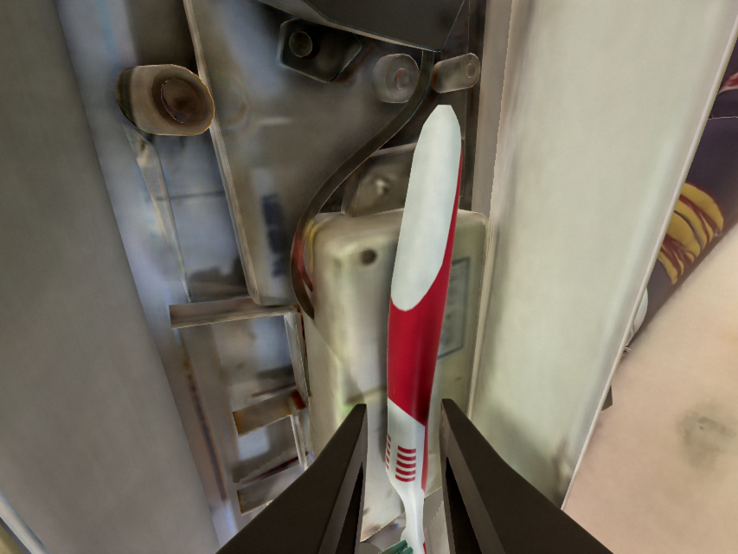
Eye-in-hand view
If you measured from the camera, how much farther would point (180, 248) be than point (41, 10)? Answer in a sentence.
The depth of point (180, 248) exceeds that of point (41, 10) by 32 millimeters.
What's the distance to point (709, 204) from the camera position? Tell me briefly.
The depth of point (709, 204) is 1082 millimeters.
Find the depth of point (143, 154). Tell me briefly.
The depth of point (143, 154) is 99 millimeters.
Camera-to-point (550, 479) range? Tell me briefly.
Along the camera's viewing axis, point (550, 479) is 80 millimeters out.
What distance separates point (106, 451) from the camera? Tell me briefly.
The depth at point (106, 451) is 98 millimeters.
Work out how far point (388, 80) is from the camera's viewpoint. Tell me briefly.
In camera coordinates, point (388, 80) has a depth of 103 millimeters.
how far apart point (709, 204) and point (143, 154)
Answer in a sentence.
The real-world distance between point (709, 204) and point (143, 154) is approximately 1484 millimeters.
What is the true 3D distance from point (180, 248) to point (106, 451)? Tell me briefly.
Point (180, 248) and point (106, 451) are 55 millimeters apart.
